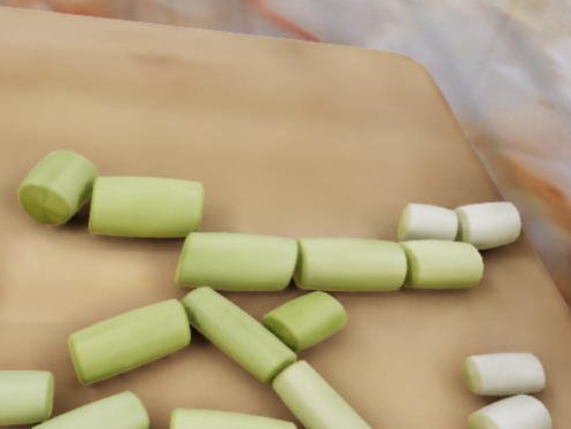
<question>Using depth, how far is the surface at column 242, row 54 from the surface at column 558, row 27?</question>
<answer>18.0 cm</answer>
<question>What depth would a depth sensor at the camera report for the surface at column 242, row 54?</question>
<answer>20.1 cm</answer>
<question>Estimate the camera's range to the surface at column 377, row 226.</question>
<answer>16.0 cm</answer>
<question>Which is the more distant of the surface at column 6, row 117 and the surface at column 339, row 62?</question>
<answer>the surface at column 339, row 62</answer>
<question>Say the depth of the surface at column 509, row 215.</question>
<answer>15.8 cm</answer>
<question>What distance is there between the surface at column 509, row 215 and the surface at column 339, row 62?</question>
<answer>7.6 cm</answer>
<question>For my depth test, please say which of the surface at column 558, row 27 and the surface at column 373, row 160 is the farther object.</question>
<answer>the surface at column 558, row 27</answer>
